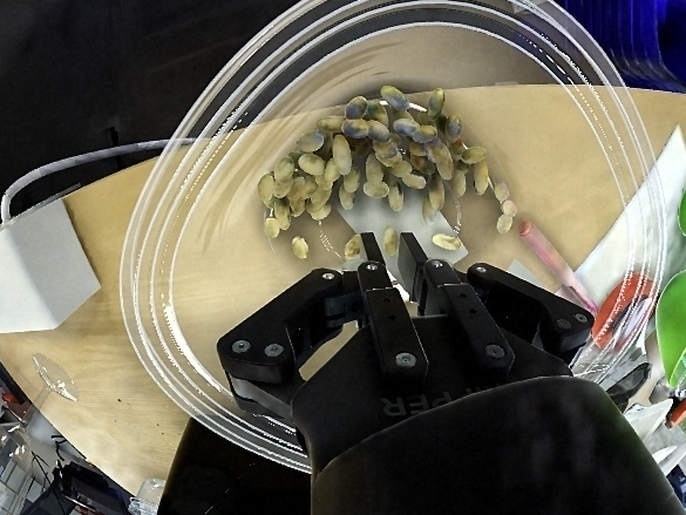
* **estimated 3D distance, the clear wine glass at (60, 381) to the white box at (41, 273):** 9 inches
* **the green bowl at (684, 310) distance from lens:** 7 inches
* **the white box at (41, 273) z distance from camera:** 6 inches
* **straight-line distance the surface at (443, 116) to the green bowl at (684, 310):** 12 inches
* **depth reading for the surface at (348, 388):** 3 inches
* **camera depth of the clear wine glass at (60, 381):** 10 inches
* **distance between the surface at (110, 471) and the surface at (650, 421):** 34 inches
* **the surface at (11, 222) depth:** 5 inches
